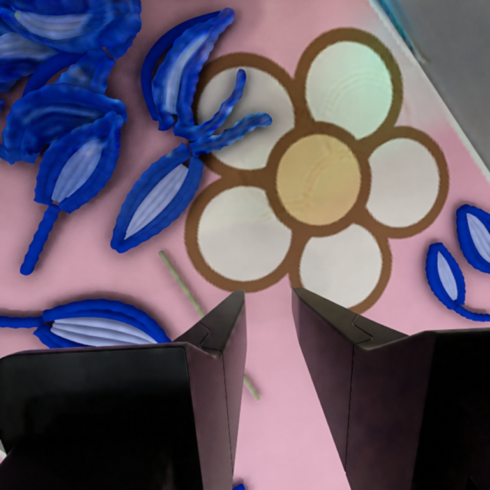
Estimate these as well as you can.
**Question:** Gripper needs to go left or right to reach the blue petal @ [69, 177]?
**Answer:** Left

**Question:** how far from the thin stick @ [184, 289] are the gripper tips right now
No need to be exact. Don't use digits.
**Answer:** Seven centimetres

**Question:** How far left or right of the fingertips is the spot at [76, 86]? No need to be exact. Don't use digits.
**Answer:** Nine centimetres to the left

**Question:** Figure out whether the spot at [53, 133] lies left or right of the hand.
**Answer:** Left

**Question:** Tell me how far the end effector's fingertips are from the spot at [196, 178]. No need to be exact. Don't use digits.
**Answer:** Eight centimetres

